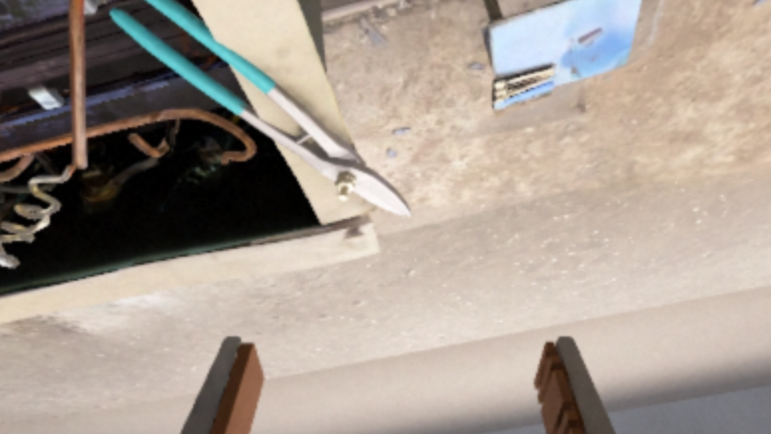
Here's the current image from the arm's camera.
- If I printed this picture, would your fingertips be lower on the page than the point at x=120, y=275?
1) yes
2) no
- 1
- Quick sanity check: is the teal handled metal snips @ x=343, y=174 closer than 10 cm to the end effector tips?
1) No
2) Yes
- 1
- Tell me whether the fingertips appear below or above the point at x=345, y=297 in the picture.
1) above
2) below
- 2
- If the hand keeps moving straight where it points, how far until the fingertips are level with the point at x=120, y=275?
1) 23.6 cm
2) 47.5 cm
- 1
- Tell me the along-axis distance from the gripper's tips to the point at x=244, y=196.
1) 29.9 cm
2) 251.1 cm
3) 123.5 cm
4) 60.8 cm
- 1
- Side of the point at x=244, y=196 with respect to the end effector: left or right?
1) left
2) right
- 1
